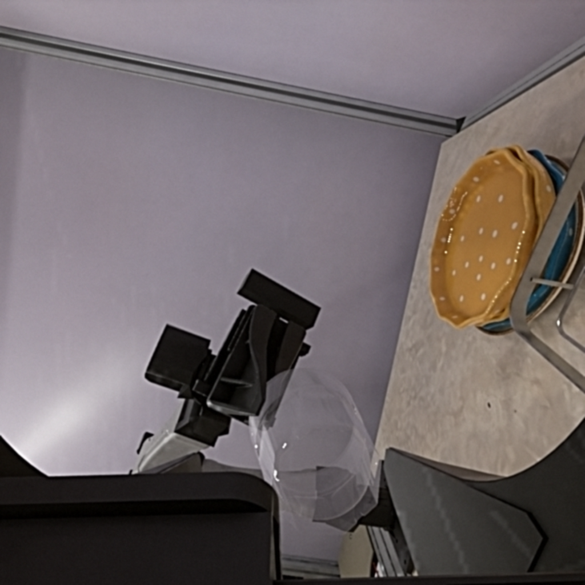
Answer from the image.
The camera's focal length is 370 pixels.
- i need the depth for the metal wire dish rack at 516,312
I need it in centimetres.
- 26.1 cm
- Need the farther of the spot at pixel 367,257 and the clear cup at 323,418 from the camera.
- The spot at pixel 367,257
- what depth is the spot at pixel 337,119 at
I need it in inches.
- 31.3 in
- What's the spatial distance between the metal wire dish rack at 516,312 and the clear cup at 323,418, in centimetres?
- 16.0 cm
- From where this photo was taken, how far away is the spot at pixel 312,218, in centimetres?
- 82.1 cm
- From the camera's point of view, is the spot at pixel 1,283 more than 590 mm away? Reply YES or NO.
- YES
